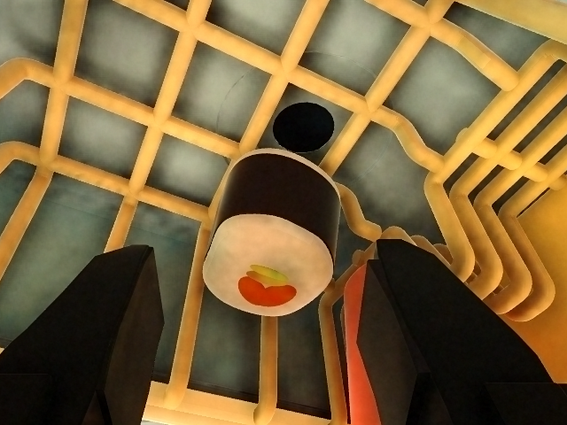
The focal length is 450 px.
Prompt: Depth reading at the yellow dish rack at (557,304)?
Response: 11.7 centimeters

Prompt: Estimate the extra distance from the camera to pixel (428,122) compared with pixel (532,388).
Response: 7.1 centimeters

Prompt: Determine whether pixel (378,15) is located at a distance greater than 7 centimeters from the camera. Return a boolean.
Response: true

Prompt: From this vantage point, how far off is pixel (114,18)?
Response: 11.0 centimeters

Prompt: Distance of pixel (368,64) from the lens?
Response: 12.0 centimeters

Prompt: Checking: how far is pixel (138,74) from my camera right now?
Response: 11.9 centimeters

